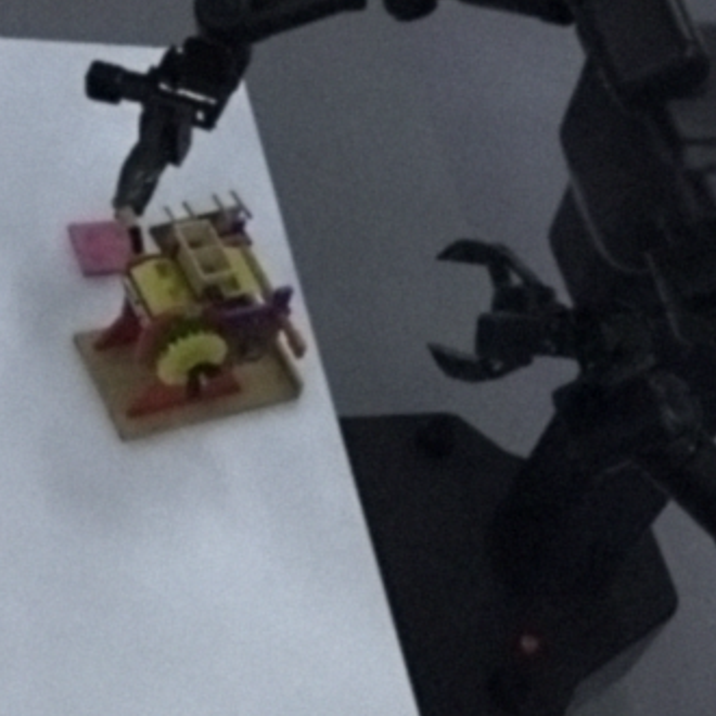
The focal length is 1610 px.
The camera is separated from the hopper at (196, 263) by 1.91 m.
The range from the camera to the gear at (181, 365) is 1.92 m.
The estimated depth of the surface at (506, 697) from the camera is 2.47 m.
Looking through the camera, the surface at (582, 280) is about 2.01 m away.
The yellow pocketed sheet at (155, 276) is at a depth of 1.95 m.
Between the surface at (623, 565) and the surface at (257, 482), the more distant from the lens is the surface at (623, 565).
